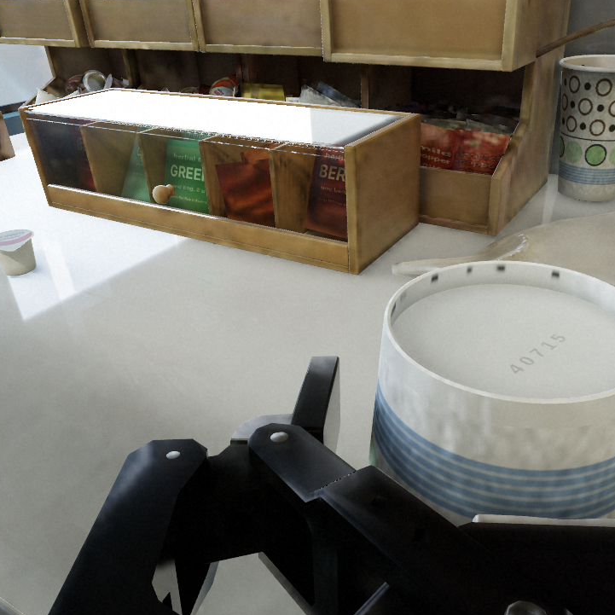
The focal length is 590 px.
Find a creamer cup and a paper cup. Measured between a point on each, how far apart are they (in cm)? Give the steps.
Creamer cup: pixel (16, 258), depth ≈ 44.9 cm
Paper cup: pixel (596, 129), depth ≈ 52.4 cm
Gap in the image plane ≈ 48.7 cm
Depth gap = 52.4 - 44.9 = 7.5 cm
Total distance = sqrt(gap in the image plane^2 + depth gap^2) = sqrt(48.7^2 + 7.5^2) = 49.3 cm
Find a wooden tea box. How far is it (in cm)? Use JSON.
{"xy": [260, 192], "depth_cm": 45.1}
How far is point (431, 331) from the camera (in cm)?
14.2
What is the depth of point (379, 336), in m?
0.37
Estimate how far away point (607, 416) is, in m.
0.11
